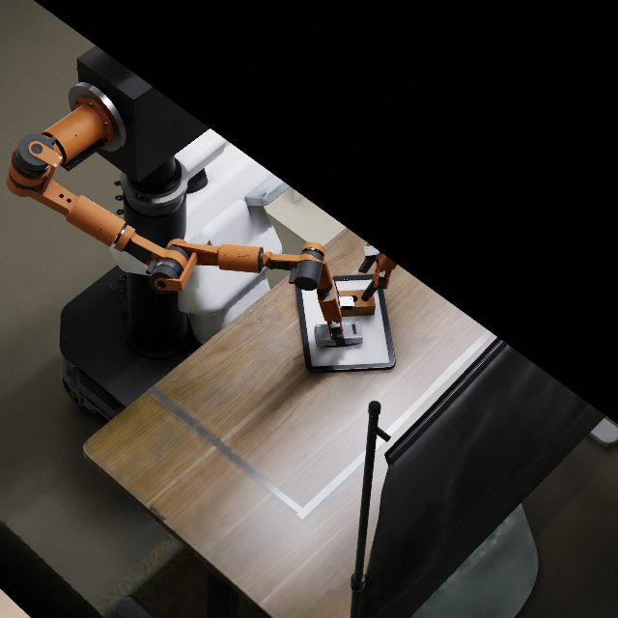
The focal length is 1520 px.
What's the range from the camera to the surface at (10,589)? Answer in a sentence. Answer: The surface at (10,589) is at a depth of 4.15 m.
Under 10 m from the camera, the surface at (25,500)? (yes/no) Answer: yes
Report the point-to-point distance between the surface at (141,51) and the surface at (243,519). Answer in a sentence. Answer: The 3D distance between the surface at (141,51) and the surface at (243,519) comes to 1.61 m.
What is the distance between the camera and the surface at (97,254)? Answer in a sentence. Answer: The surface at (97,254) lies at roughly 4.86 m from the camera.
Tell me if the surface at (141,51) is beyond 0.97 m from the camera. (yes/no) Answer: yes
Where along the depth axis is the surface at (534,583), counting from the camera? Answer in a sentence. Answer: From where the picture was taken, the surface at (534,583) is about 4.24 m away.
